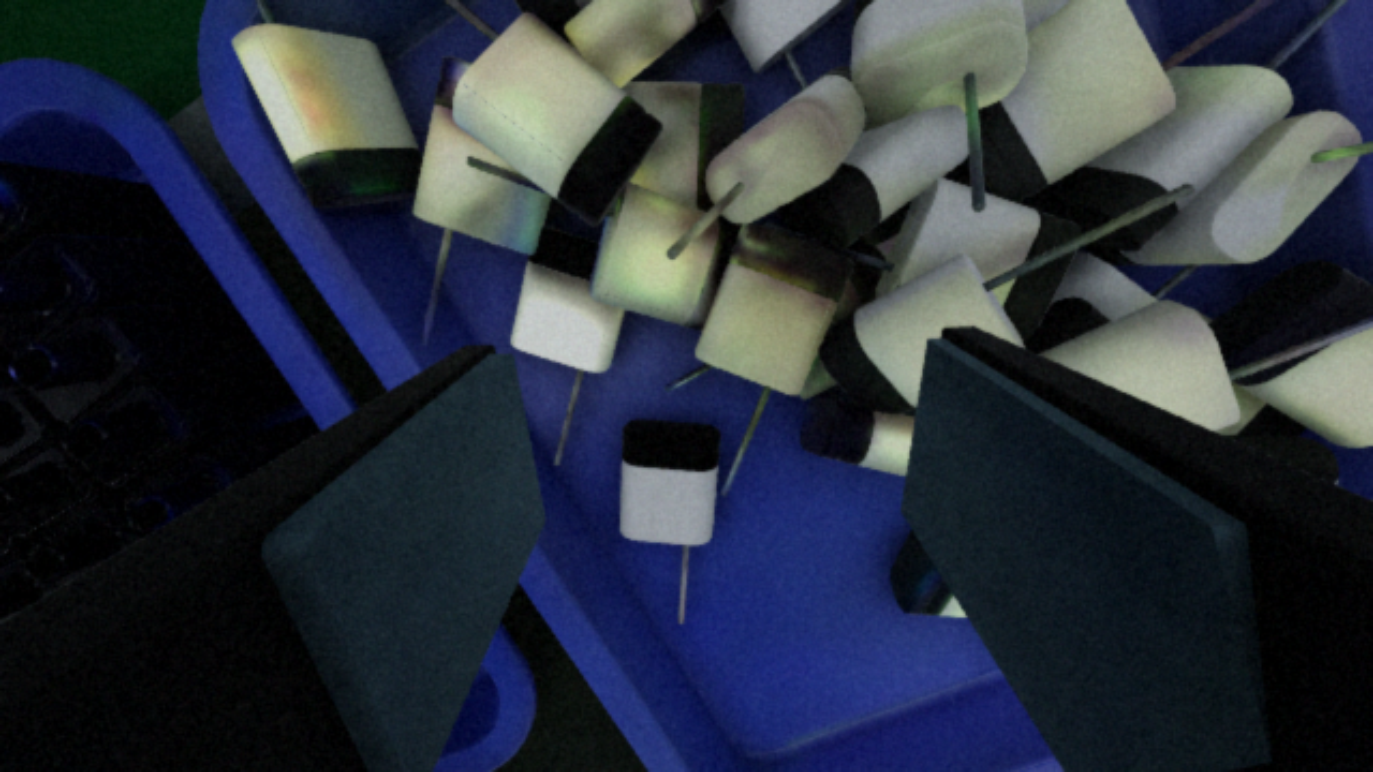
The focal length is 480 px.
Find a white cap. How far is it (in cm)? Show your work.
Location: (685, 462)
Opposite edges: (620, 517), (711, 525)
Apparent size = √((711 − 620)² + (525 − 517)²) = 91 px
Physical size ≈ 3.7 cm
Distance from the camera = focal length × physical size / apparent size = 480 × 3.7 / 91 = 19.5 cm
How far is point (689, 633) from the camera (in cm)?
22.7
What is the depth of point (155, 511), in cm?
15.3
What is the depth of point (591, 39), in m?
0.137
